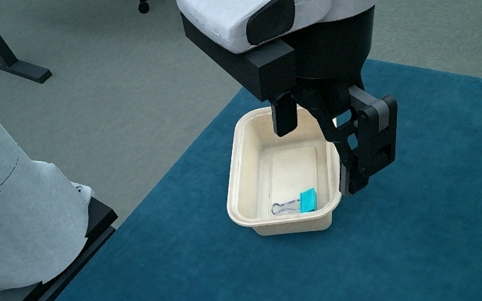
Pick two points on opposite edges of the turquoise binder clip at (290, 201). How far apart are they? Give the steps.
Physical span ≈ 5.4 cm
Endpoints: (272, 204), (316, 199)
Span in pixels = √((316 − 272)² + (204 − 199)²) = 44 px
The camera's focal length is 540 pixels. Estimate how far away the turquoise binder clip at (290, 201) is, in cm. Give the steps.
Distance from the camera = focal length × physical span / span in pixels = 540 × 5.4 / 44 = 66.3 cm
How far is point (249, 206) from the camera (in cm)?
62.7
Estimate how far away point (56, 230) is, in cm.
64.3
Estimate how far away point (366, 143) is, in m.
0.360
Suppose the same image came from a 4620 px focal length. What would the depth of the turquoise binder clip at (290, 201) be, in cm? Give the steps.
Distance from the camera = focal length × physical span / span in pixels = 4620 × 5.4 / 44 = 567.0 cm
